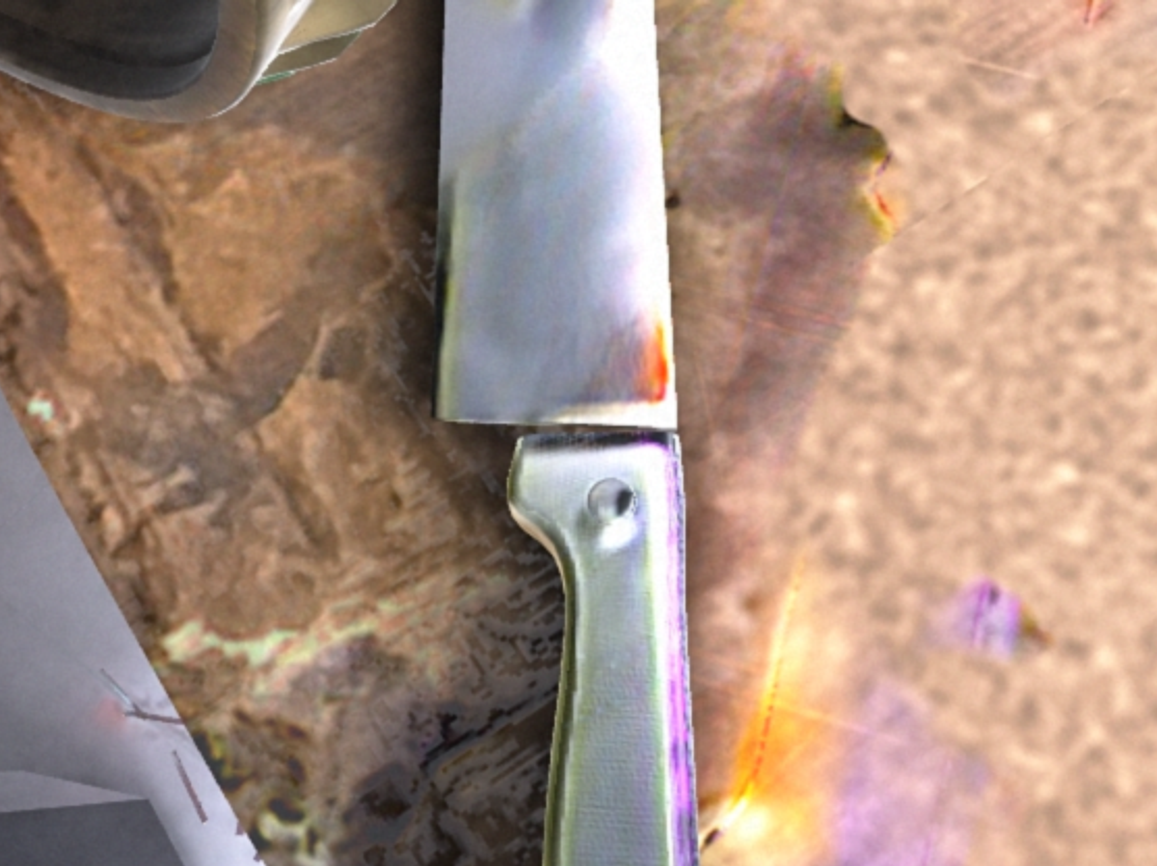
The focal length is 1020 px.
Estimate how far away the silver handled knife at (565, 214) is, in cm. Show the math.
Real size ≈ 3.1 cm
Endpoints: (438, 214), (664, 214)
Apparent size = 664 - 438 = 226 px
Distance = focal length × real size / apparent size = 1020 × 3.1 / 226 = 14.0 cm
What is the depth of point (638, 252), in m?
0.139
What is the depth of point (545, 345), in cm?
13.5
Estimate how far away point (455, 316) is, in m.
0.136
